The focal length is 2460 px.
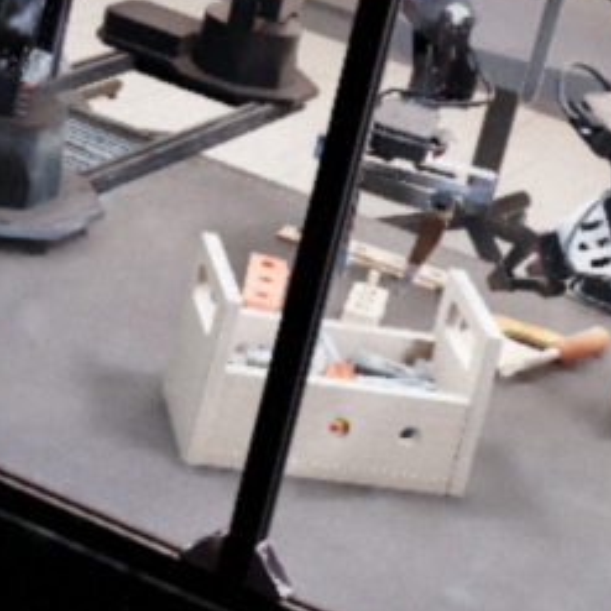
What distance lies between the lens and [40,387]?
5.823ft

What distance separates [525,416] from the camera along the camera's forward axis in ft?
6.33

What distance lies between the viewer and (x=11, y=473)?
1.60 m

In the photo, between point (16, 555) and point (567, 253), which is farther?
point (567, 253)

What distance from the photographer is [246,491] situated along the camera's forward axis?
1.51 metres

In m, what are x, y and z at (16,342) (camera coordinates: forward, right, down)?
(1.837, -0.216, 0.028)

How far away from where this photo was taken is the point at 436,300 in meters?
2.12

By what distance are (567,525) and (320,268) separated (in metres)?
0.40

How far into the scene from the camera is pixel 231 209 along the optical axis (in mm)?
2217

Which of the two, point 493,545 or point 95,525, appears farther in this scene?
point 493,545

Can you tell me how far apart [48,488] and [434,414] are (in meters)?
0.30

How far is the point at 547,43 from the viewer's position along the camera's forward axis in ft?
13.03

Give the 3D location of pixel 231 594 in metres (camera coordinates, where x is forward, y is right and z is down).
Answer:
(1.540, -0.046, 0.181)

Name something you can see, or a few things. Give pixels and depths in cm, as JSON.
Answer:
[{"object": "wooden toolbox", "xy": [424, 466], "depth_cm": 174.7}, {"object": "perforated block", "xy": [263, 288], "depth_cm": 202.3}]

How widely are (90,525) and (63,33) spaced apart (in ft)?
2.97

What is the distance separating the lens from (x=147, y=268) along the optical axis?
2036 millimetres

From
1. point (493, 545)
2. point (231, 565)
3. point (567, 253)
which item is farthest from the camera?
point (567, 253)

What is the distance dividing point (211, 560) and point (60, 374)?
1.033ft
